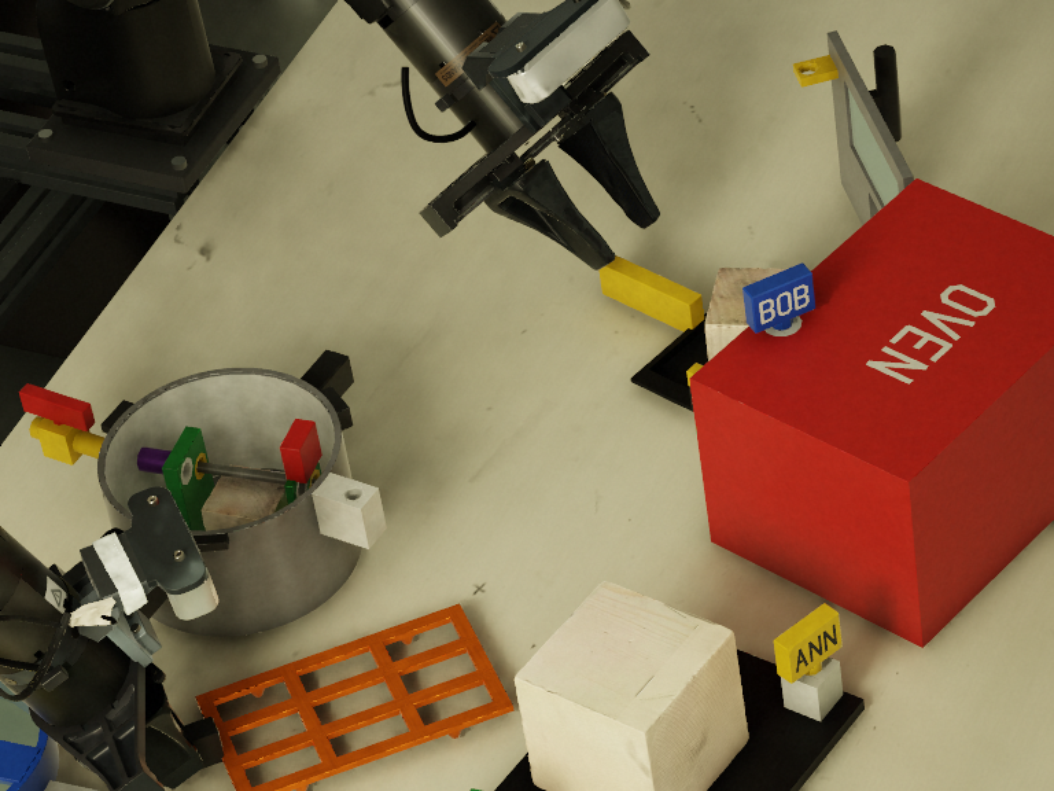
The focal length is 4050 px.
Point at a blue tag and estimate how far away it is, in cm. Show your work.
Location: (781, 306)
Edge pixels: (745, 316), (813, 288)
Apparent size = sqrt((813 - 745)^2 + (316 - 288)^2) = 74 px
Actual size: about 3.8 cm
Distance = focal length * actual size / apparent size = 4050 * 3.8 / 74 = 208.0 cm
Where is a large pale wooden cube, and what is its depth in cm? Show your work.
Location: (666, 672)
Edge pixels: (516, 685), (740, 685)
Apparent size = 740 - 516 = 224 px
Actual size: about 11.4 cm
Distance = focal length * actual size / apparent size = 4050 * 11.4 / 224 = 206.1 cm
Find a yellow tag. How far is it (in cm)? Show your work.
Location: (796, 642)
Edge pixels: (776, 670), (839, 624)
Apparent size = sqrt((839 - 776)^2 + (670 - 624)^2) = 78 px
Actual size: about 3.9 cm
Distance = focal length * actual size / apparent size = 4050 * 3.9 / 78 = 202.5 cm
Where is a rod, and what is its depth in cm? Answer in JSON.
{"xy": [258, 473], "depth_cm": 217.5}
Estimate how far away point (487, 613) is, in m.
2.153
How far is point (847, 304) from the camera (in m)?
2.121
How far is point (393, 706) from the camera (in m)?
2.093
